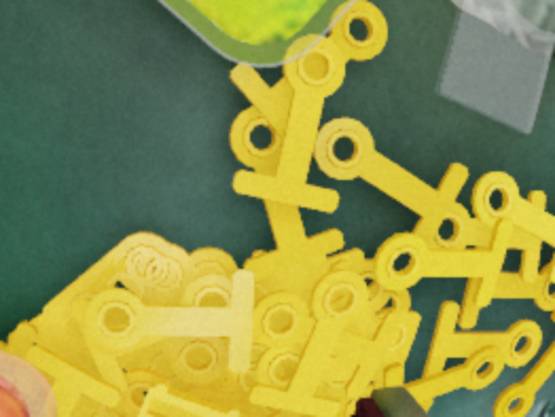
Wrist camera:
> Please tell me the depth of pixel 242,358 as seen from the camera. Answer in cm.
Depth: 17.6 cm.
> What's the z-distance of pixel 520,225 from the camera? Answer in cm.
It's 19.4 cm away.
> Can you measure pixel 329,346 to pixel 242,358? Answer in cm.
Straight line: 3.1 cm.
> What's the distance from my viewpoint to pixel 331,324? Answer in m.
0.184 m, roughly.
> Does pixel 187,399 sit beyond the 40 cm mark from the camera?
no
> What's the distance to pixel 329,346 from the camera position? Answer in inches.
Roughly 7.3 in.
